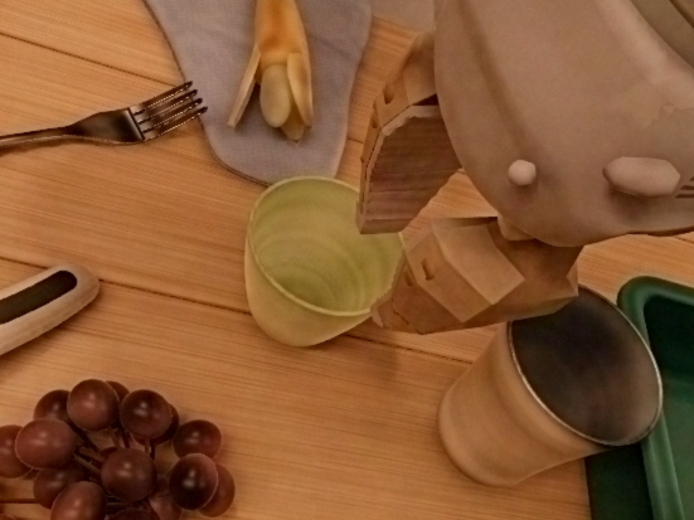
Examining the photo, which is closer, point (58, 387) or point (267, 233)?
point (58, 387)

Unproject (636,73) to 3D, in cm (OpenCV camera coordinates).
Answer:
(5.7, -3.7, 14.1)

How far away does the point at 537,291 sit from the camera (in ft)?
0.685

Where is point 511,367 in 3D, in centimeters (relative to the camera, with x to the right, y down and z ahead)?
(7.0, 4.5, 30.6)

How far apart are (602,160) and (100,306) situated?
274mm

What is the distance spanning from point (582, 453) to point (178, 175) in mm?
262

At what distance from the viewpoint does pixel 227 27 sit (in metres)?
0.495

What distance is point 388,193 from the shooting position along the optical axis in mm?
281

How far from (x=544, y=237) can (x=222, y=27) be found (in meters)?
0.373

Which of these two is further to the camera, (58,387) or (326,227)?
(326,227)

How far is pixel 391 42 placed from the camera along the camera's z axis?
1.858 ft

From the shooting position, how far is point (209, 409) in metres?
0.348

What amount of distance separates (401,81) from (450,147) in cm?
4.1

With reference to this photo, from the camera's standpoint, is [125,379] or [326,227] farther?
[326,227]

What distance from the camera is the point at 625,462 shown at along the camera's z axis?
14.28 inches

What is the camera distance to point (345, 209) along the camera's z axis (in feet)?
1.260

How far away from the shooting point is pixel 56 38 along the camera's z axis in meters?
0.446

